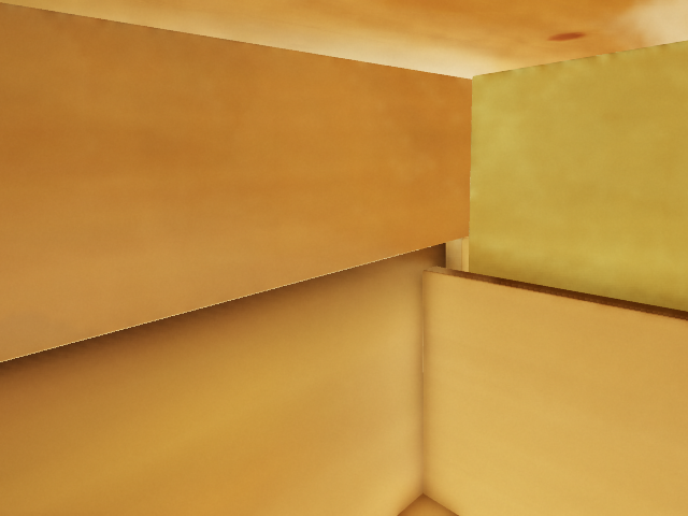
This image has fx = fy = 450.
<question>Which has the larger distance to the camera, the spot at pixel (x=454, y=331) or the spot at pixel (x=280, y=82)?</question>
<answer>The spot at pixel (x=454, y=331).</answer>
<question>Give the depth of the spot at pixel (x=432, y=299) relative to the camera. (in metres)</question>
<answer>0.221 m.</answer>
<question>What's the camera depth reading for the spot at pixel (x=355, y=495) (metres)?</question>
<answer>0.211 m.</answer>
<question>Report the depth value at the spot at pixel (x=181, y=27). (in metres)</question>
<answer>0.160 m.</answer>
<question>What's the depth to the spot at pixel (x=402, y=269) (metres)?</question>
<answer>0.213 m.</answer>
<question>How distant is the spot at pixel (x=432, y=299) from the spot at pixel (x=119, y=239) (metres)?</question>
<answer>0.146 m.</answer>
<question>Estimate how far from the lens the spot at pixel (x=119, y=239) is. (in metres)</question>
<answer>0.118 m.</answer>
